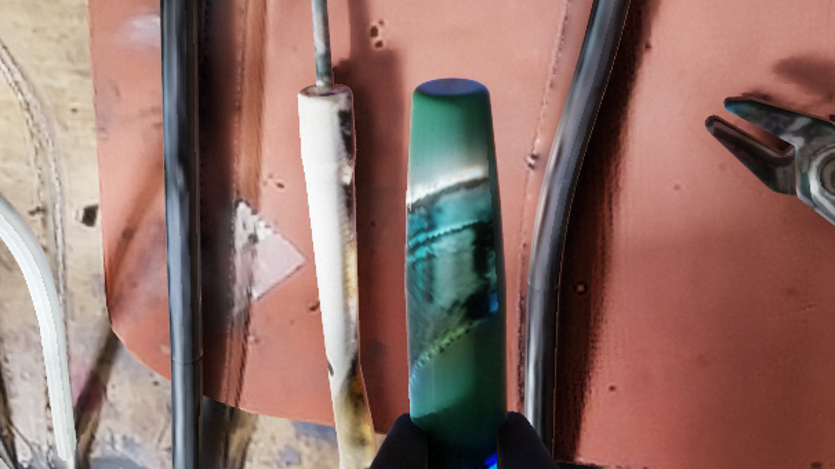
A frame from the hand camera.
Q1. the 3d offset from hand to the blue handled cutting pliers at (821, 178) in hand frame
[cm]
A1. Right by 5.2 centimeters, up by 1.3 centimeters, forward by 3.9 centimeters

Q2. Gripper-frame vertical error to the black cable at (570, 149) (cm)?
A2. Up by 1.4 centimeters

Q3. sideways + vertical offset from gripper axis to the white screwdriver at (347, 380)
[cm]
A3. Left by 1.7 centimeters, down by 2.6 centimeters

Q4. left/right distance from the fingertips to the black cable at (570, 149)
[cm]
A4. Right by 1.7 centimeters

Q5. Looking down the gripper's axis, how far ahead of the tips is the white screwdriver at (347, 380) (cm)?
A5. Approx. 4.3 centimeters

